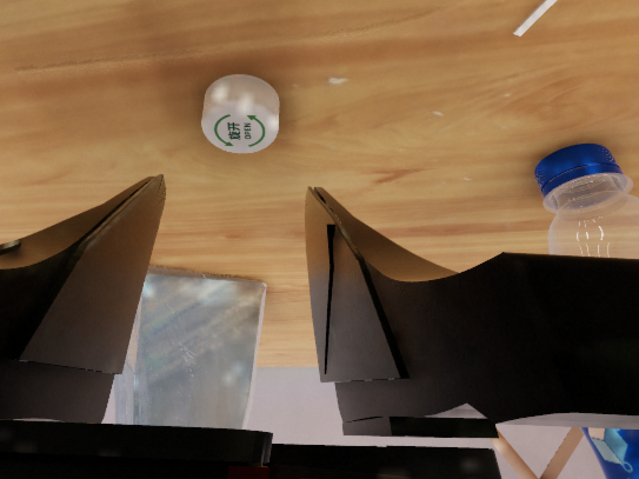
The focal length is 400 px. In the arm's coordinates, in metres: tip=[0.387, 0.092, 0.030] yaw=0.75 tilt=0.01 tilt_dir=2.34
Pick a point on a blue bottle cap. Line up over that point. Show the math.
Blue bottle cap: at (597, 152)
Spot straight below the gripper: (239, 129)
Gap right in the picture ≈ 0.153 m
Gap up in the picture ≈ -0.014 m
Picture right, in the arm's axes = (cos(yaw), sin(yaw)) = (cos(0.75), sin(0.75)) = (0.732, 0.682)
Picture up, in the arm's axes = (-sin(yaw), cos(yaw)) = (-0.682, 0.732)
Move = gap right × picture right + gap up × picture up = 0.153 × (0.732, 0.682) + (-0.014) × (-0.682, 0.732) = (0.122, 0.094) m
Goal = tip + move = (0.387, 0.092) + (0.122, 0.094) = (0.509, 0.186) m
Distance to move = √(0.122² + 0.094²) = 0.154 m
Lined up before the move (within 0.02 m)? 0.154 ≥ 0.02, so no
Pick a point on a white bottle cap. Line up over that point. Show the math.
White bottle cap: at (246, 101)
Spot straight below the gripper: (239, 129)
Gap right in the picture ≈ 0.003 m
Gap up in the picture ≈ 0.014 m
Picture right, in the arm's axes = (cos(yaw), sin(yaw)) = (cos(0.75), sin(0.75)) = (0.732, 0.682)
Picture up, in the arm's axes = (-sin(yaw), cos(yaw)) = (-0.682, 0.732)
Move = gap right × picture right + gap up × picture up = 0.003 × (0.732, 0.682) + 0.014 × (-0.682, 0.732) = (-0.007, 0.012) m
Goal = tip + move = (0.387, 0.092) + (-0.007, 0.012) = (0.380, 0.104) m
Distance to move = √((-0.007)² + 0.012²) = 0.014 m
Lined up before the move (within 0.02 m)? 0.014 < 0.02, so yes
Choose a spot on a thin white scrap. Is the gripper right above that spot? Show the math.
Thin white scrap: at (520, 28)
Spot straight below the gripper: (239, 129)
Gap right in the picture ≈ 0.091 m
Gap up in the picture ≈ 0.039 m
Picture right, in the arm's axes = (cos(yaw), sin(yaw)) = (cos(0.75), sin(0.75)) = (0.732, 0.682)
Picture up, in the arm's axes = (-sin(yaw), cos(yaw)) = (-0.682, 0.732)
Move = gap right × picture right + gap up × picture up = 0.091 × (0.732, 0.682) + 0.039 × (-0.682, 0.732) = (0.040, 0.091) m
Goal = tip + move = (0.387, 0.092) + (0.040, 0.091) = (0.427, 0.183) m
Distance to move = √(0.040² + 0.091²) = 0.099 m
Lined up (within 0.02 m)? 0.099 ≥ 0.02, so no
